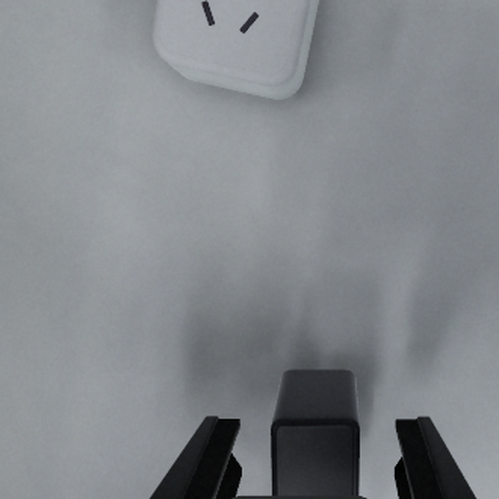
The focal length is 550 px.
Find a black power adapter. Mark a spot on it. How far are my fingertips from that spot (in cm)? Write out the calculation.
Where the fingertips would meet: at (318, 441), depth ≈ 19.6 cm
Black power adapter: at (312, 425), depth ≈ 17.7 cm
Ahead = object depth - fingertip depth = 17.7 - 19.6 = -1.9 cm
Right of the fingertips ≈ -0.1 cm
Down from the fingertips ≈ -1.1 cm
Straight-line distance = √(ahead² + right² + down²) = √((-1.9)² + (-0.1)² + (-1.1)²) = 2.2 cm
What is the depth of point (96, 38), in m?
0.216
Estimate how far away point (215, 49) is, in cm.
18.6
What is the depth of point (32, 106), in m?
0.220
